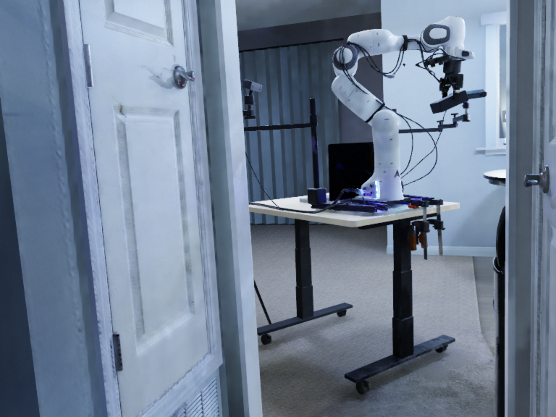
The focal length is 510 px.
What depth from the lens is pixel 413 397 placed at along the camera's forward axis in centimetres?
210.6

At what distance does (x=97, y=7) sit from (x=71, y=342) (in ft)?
2.406

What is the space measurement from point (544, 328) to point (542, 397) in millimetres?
191

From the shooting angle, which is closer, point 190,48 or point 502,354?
point 190,48

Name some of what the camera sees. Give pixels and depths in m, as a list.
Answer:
- dark rectangular box (443, 106): 2.199 m

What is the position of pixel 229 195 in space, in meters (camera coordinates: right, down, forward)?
(-0.158, -0.041, 1.664)

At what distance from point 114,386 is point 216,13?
1.105 meters

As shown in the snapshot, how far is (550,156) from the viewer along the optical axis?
1.173 metres

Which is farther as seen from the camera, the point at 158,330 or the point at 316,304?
the point at 316,304

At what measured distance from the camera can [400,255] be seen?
2.235 m

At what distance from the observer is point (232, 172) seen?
1.649 metres

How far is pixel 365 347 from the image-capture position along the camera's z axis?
2.633 metres

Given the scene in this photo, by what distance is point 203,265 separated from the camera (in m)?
1.617

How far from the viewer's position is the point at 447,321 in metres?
2.929

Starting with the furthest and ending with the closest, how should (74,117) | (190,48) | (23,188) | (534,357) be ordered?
(190,48), (534,357), (74,117), (23,188)

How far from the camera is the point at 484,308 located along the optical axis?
3.110 meters

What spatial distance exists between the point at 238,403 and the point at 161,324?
21.49 inches

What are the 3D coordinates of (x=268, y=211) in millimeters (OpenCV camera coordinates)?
(-46, 12, 2439)
